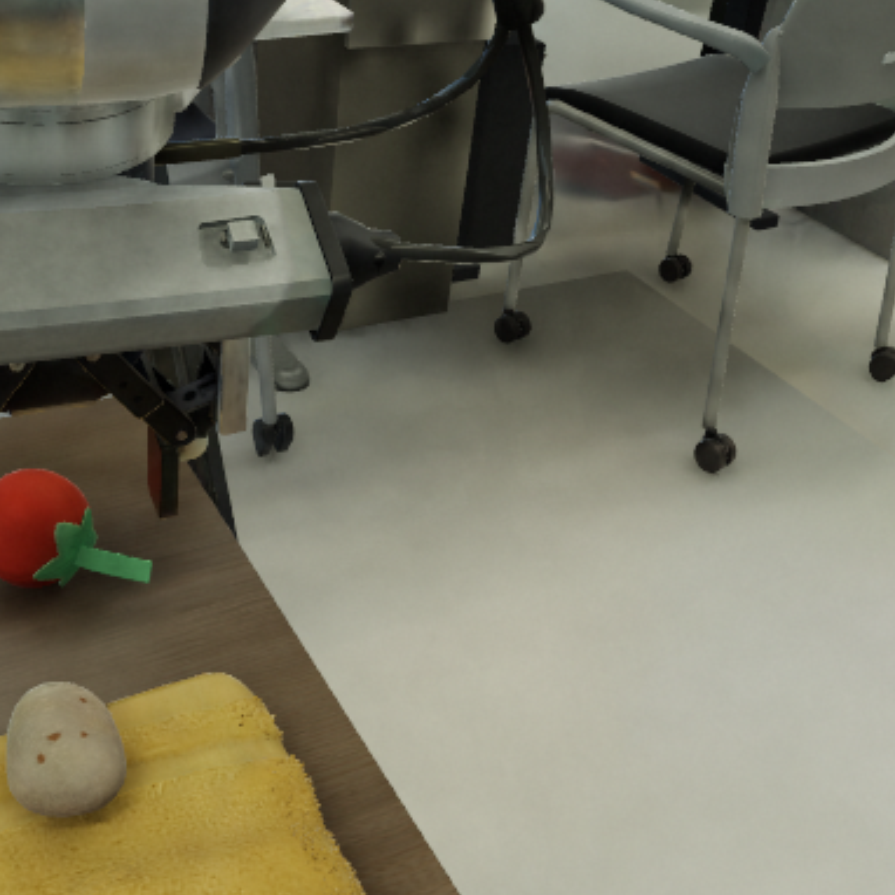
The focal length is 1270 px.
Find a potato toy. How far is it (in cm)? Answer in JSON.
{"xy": [64, 774], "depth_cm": 43.2}
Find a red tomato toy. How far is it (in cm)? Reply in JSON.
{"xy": [26, 544], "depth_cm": 56.0}
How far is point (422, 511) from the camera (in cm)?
183.8
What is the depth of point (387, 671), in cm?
155.6
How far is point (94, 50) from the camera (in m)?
0.259
